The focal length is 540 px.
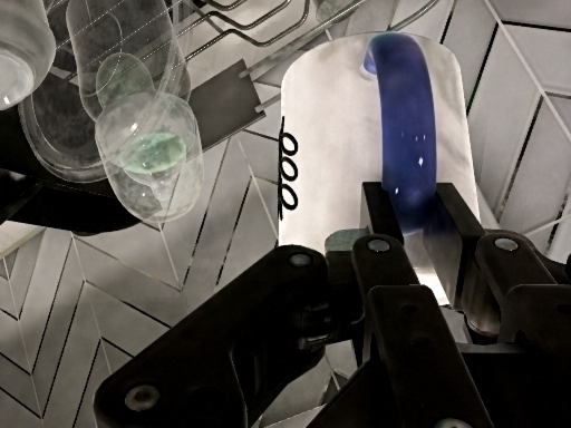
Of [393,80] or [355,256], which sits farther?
[393,80]

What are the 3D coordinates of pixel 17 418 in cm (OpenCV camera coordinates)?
(-38.7, 29.5, 78.0)

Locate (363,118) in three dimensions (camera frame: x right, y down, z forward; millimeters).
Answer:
(28, -35, 197)

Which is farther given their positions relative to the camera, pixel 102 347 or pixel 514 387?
pixel 102 347

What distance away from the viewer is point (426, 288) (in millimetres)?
100

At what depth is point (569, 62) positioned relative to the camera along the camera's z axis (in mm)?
478

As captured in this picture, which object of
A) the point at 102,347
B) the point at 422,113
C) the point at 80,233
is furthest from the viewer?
the point at 102,347

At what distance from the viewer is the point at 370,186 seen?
0.159 metres

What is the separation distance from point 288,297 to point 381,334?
0.082ft

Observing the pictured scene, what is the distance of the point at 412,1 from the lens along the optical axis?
553 mm

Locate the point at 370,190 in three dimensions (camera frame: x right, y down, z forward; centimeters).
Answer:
(2.5, -0.7, 15.7)

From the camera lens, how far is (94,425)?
70.8cm

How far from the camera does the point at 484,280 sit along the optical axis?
124mm

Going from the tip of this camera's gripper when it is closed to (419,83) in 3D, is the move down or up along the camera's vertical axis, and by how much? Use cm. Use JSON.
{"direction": "up", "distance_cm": 3.6}

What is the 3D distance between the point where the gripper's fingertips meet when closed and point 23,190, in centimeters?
30.1

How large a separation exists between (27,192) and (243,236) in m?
0.277

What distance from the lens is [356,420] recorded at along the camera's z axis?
81 millimetres

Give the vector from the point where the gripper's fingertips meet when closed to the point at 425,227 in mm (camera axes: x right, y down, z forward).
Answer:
(7, 5, 0)

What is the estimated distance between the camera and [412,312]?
0.093 metres

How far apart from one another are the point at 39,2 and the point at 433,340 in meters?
0.278

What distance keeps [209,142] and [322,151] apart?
11.49 inches

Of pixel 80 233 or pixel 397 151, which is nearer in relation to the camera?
pixel 397 151

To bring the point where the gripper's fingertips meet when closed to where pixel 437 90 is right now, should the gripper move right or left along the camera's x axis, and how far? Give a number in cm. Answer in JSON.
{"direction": "right", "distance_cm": 2.2}

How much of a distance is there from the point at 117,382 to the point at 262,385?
3.3 centimetres

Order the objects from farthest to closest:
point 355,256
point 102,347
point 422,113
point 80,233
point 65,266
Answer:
point 65,266 → point 102,347 → point 80,233 → point 422,113 → point 355,256

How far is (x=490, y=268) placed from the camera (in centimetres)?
11.7

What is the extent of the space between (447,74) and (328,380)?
0.415 m
